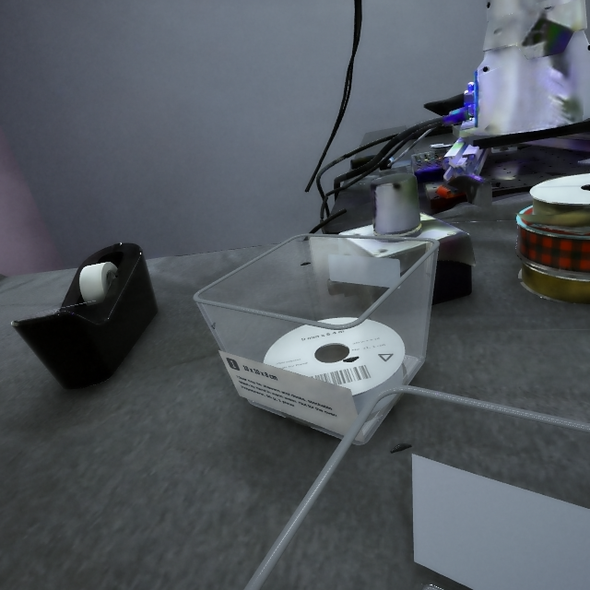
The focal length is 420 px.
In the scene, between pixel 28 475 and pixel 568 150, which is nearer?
pixel 28 475

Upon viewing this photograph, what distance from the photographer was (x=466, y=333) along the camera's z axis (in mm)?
277

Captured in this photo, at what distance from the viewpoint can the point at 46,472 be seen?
236mm

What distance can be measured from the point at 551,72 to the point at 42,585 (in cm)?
67.9

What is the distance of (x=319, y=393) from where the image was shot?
19.6cm

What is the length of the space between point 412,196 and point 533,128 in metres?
0.357

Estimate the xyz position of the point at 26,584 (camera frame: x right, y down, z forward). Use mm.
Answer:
(-113, 121, 177)

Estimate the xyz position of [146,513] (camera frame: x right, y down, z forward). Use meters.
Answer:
(-0.070, 0.103, 0.198)

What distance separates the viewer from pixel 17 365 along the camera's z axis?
1.194 ft

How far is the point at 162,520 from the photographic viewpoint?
19.3cm

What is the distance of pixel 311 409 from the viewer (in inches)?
8.25

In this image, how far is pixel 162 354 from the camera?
0.332 m

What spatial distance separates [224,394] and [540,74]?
0.553 m

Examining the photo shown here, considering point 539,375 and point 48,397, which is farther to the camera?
point 48,397

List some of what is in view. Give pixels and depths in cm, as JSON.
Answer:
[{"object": "clear bin", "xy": [277, 311], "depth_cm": 26.9}, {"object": "gold ribbon spool", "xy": [551, 289], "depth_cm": 29.4}, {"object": "black tape dispenser", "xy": [107, 319], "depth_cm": 31.8}]

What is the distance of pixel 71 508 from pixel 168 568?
71 millimetres

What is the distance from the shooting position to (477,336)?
10.64 inches

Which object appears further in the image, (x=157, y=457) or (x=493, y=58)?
(x=493, y=58)
